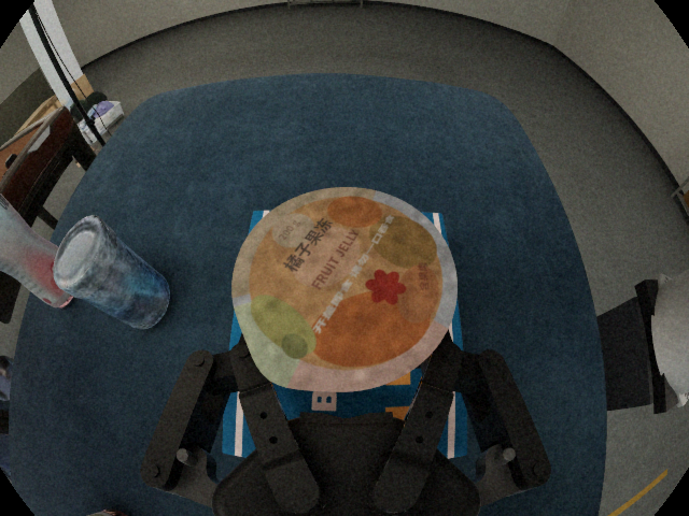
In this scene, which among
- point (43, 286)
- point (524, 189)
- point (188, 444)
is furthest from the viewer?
point (524, 189)

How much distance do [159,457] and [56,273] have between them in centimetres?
15.6

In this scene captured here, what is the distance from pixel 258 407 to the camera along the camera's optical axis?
0.251 ft

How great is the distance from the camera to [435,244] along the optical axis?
0.112 m

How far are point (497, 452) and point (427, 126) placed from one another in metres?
0.356

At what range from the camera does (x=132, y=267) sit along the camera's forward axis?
162 millimetres

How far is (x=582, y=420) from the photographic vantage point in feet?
0.508

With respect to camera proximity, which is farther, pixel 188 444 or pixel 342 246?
pixel 342 246

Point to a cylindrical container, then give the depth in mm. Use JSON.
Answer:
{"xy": [126, 280], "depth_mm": 154}

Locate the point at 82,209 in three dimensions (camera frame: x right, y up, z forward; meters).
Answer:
(-0.375, 0.070, 0.267)

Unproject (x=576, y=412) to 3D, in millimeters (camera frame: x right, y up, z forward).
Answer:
(209, -139, 160)

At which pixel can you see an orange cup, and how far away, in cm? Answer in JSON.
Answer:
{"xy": [355, 302], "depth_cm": 9.9}

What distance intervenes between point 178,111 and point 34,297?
366mm

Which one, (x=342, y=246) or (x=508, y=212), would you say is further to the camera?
(x=508, y=212)

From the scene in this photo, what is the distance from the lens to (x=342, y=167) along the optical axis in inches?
11.19

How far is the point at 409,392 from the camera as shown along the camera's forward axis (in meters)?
0.136

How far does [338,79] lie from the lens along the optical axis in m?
0.389

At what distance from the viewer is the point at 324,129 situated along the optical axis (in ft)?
1.040

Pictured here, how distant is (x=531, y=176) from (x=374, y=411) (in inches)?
13.05
